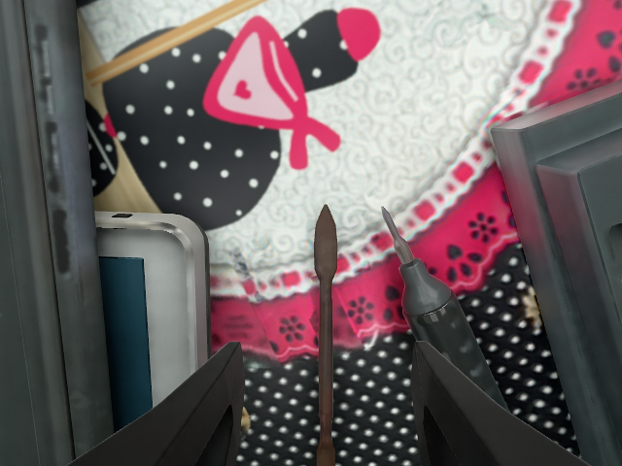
The Euclidean distance from point (265, 21) to the dark grey bit case seen at (566, 121) measures 8.7 centimeters.
Point (190, 428) appears at a camera distance of 7.3 centimeters.
As far as I can tell, the dark grey bit case seen at (566, 121) is 11.3 centimeters from the camera.
Along the camera's viewing axis, point (112, 449) is 6.4 centimeters out.
Point (376, 190) is at a depth of 14.4 centimeters.
Of point (270, 277) and point (559, 240), the one sitting further away is point (270, 277).
Relative to the camera, point (265, 21) sits at a depth of 13.3 centimeters.
